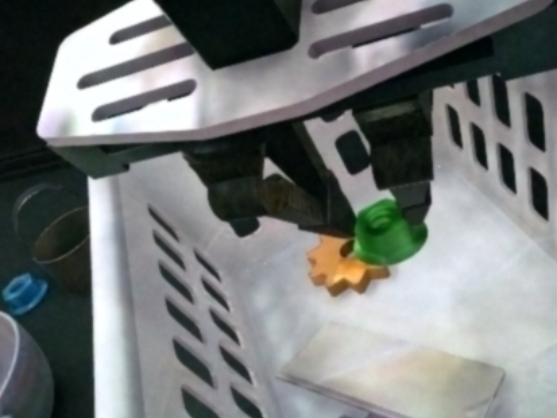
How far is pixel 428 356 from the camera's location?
26.5 cm

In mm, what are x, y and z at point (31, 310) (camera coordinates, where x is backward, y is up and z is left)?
(-452, -74, 179)

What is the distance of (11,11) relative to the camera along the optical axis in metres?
0.526

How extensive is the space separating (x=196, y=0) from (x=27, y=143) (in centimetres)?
55.6

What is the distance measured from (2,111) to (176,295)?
44.3cm

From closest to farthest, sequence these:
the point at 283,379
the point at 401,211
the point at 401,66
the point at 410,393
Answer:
the point at 401,66
the point at 401,211
the point at 410,393
the point at 283,379

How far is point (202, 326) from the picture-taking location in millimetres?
265

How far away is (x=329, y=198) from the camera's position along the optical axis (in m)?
0.244

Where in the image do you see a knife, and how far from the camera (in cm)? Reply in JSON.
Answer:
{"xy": [343, 352], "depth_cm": 28.5}

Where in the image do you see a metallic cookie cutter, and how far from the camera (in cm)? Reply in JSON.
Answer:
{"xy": [64, 248], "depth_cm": 46.9}

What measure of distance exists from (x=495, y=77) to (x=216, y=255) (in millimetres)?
223

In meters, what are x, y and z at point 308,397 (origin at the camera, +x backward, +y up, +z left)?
(-0.283, -0.087, -0.014)

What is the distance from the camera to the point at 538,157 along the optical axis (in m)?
0.255

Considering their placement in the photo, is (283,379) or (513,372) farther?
(283,379)

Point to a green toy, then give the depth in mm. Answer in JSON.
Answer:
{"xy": [390, 231], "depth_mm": 249}

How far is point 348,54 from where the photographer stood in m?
0.149

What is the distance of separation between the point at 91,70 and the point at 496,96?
28.6cm

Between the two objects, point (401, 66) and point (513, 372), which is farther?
point (513, 372)

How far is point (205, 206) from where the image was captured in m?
0.349

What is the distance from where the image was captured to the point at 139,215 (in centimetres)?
28.7
